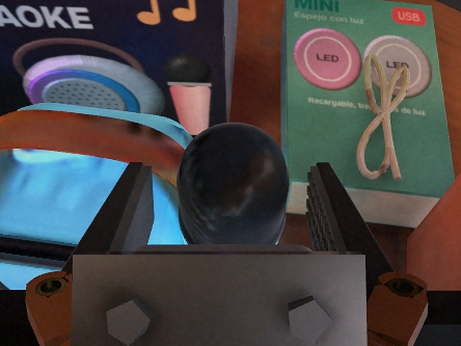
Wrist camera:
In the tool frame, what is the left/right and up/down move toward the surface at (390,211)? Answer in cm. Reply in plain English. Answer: In the tool frame, pointing the fingers straight at the surface at (390,211) calls for a shift of 8.2 cm to the right and 5.3 cm down.
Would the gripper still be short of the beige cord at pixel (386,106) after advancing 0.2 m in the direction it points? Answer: no
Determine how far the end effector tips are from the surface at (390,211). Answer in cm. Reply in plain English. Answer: The separation between the fingertips and the surface at (390,211) measures 12.6 cm.
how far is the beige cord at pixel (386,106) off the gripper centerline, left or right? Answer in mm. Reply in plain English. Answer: The side offset from the fingertips to the beige cord at pixel (386,106) works out to 79 mm to the right.
